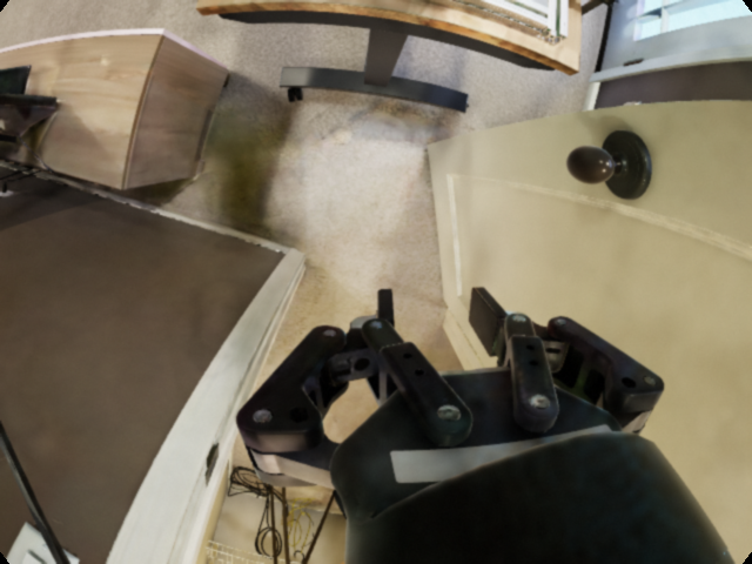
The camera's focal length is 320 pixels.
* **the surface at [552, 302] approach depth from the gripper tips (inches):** 9.7
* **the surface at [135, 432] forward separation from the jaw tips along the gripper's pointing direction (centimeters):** 4.8
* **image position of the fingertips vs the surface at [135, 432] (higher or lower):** higher
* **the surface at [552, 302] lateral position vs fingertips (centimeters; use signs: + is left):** -24.9
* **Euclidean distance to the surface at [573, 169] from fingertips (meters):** 0.191
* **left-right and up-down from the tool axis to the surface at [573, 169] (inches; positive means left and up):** [-5.7, 3.2]
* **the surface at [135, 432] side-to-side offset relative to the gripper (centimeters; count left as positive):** 33.2
